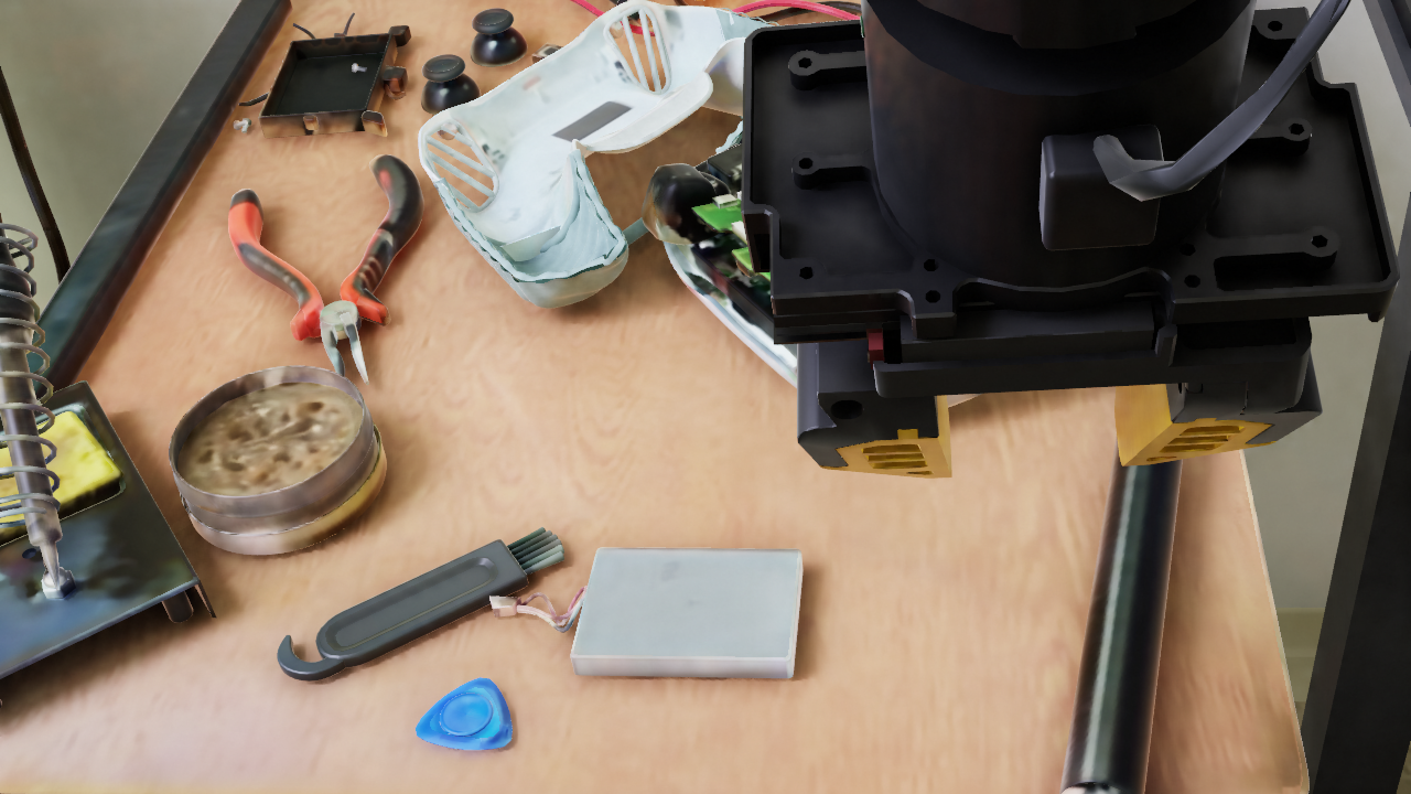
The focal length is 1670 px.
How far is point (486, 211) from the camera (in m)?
0.629
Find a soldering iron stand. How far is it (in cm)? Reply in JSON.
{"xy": [114, 578], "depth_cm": 47.8}
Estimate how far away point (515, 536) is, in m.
0.499
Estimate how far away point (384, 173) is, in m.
0.635
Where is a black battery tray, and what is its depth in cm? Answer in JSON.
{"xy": [316, 87], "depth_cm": 71.6}
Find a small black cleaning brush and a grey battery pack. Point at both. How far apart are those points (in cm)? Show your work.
Small black cleaning brush: pixel (337, 636), depth: about 47.0 cm
Grey battery pack: pixel (718, 602), depth: about 45.9 cm
Offset across the image: about 10.8 cm
Depth offset = 47.0 - 45.9 = 1.1 cm
Distance = sqrt(offset across the image^2 + depth offset^2) = sqrt(10.8^2 + 1.1^2) = 10.9 cm
